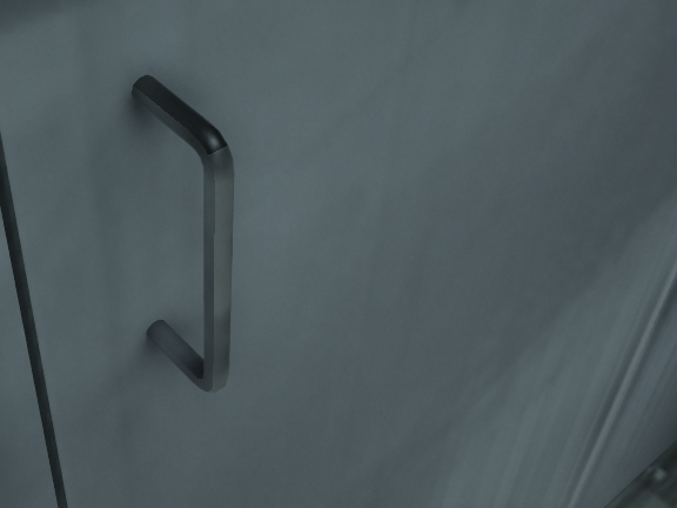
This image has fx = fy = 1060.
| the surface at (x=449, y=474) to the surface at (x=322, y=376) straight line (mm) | 230 |
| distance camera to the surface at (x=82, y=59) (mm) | 253 |
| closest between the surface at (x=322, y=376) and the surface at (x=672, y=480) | surface at (x=322, y=376) |
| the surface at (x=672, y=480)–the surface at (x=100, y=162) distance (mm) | 975 |
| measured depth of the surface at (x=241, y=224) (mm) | 339 |
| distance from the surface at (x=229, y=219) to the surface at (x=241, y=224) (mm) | 70 |
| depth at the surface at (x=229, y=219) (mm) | 269 |
